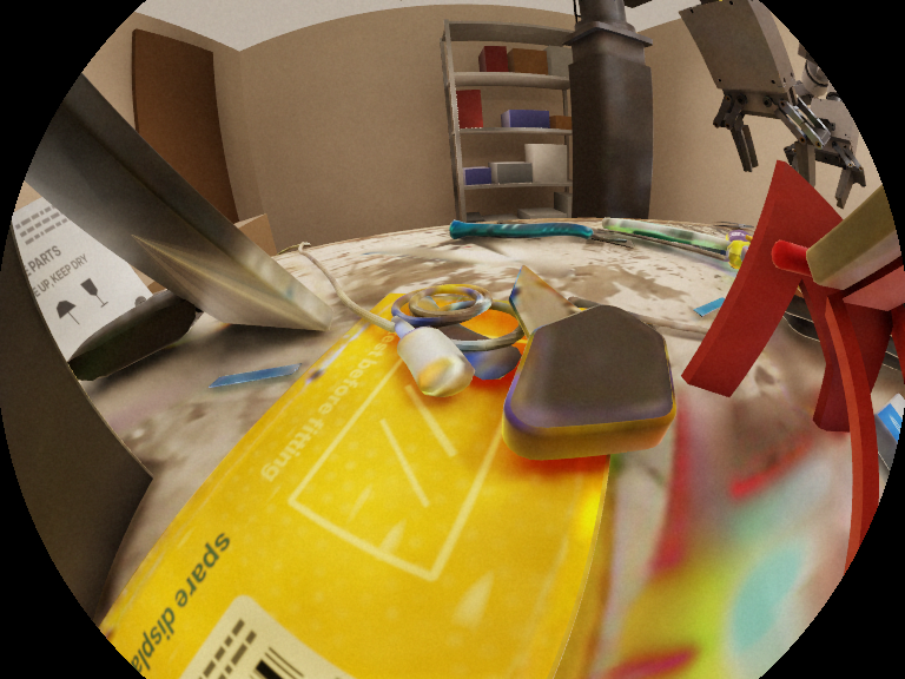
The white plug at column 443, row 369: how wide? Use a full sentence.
The width of the white plug at column 443, row 369 is 1.3 cm.

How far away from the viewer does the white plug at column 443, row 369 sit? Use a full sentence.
The distance between the lens and the white plug at column 443, row 369 is 7.0 cm.

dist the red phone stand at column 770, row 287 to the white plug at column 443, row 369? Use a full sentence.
Taking depth into account, the red phone stand at column 770, row 287 and the white plug at column 443, row 369 are 10.1 cm apart.

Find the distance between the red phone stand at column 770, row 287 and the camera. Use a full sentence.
The image puts the red phone stand at column 770, row 287 at a depth of 5.9 cm.

